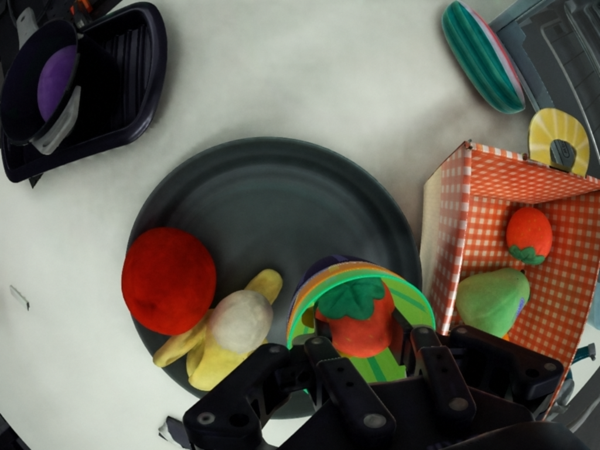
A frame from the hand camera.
The depth of the round red toy at column 168, row 285 is 16.6cm.
The toy watermelon slice at column 492, row 74 sits 18.8cm from the camera.
The distance between the lens and the black container at column 20, row 122 is 16.8cm.
The black container at column 20, row 122 and the toy watermelon slice at column 492, row 74 are 44.6cm apart.
The camera depth at the strawberry plush toy at column 534, row 228 is 19.8cm.
